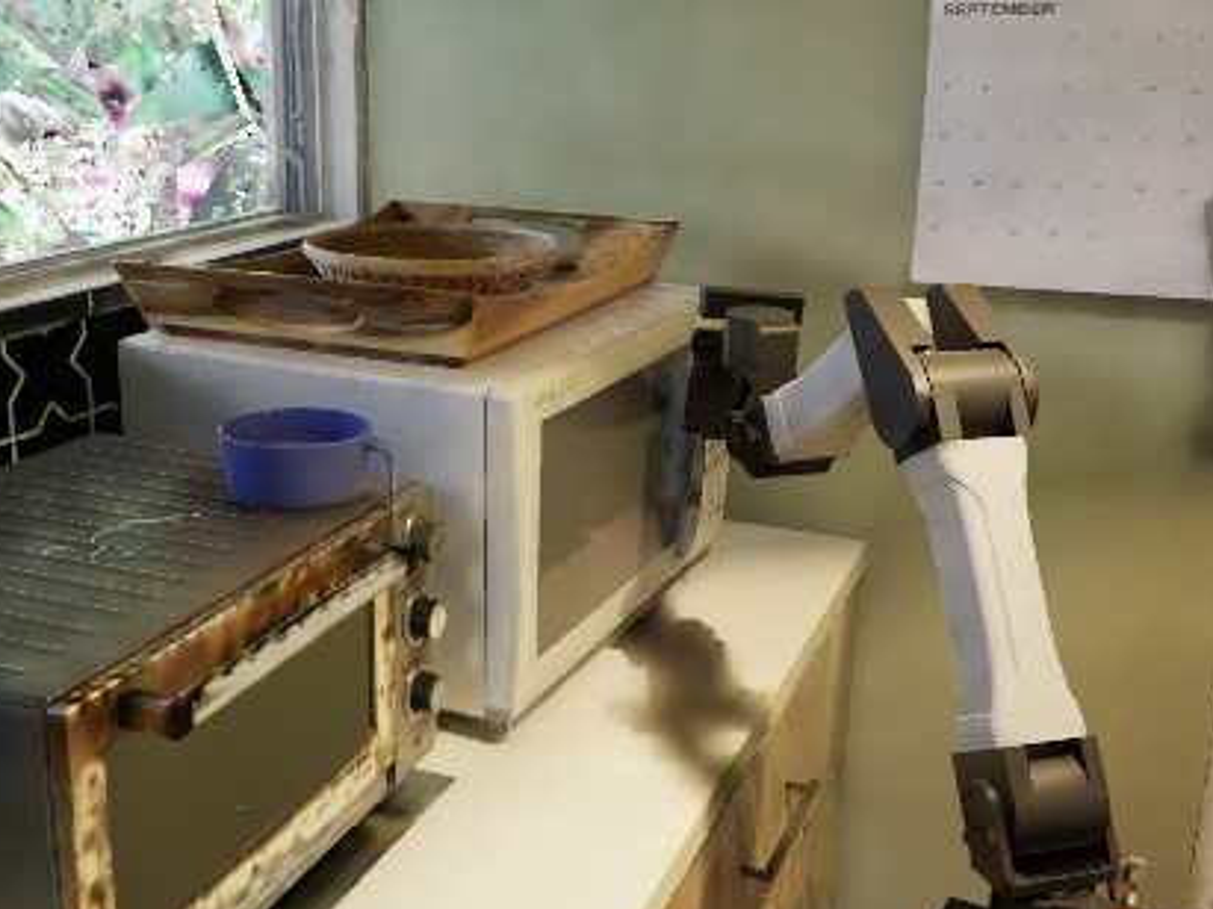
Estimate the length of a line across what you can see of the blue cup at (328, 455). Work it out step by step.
Actual span ≈ 12.0 cm
Edges: (224, 465), (397, 450)
Span in the image = sqrt((397 - 224)^2 + (465 - 450)^2) = 174 px
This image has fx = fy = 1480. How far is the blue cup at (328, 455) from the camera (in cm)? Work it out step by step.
Distance from the camera = focal length * actual span / span in the image = 1480 * 12.0 / 174 = 102.1 cm
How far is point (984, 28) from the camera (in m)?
1.512
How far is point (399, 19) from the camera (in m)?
1.784
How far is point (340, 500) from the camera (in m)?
1.028
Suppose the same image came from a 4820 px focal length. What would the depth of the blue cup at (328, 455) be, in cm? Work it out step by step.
Distance from the camera = focal length * actual span / span in the image = 4820 * 12.0 / 174 = 332.4 cm
